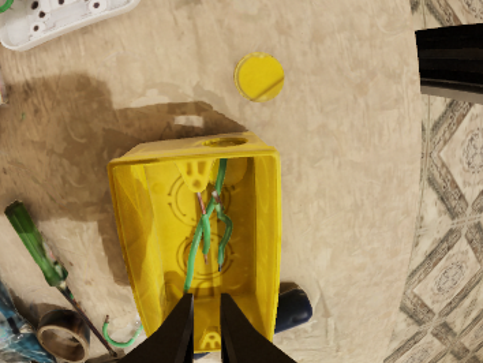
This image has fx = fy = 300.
the green screwdriver at pixel <59, 273> horizontal side vs hand = left
the brown ring horizontal side vs hand = left
the surface at <133, 205> horizontal side vs hand = left
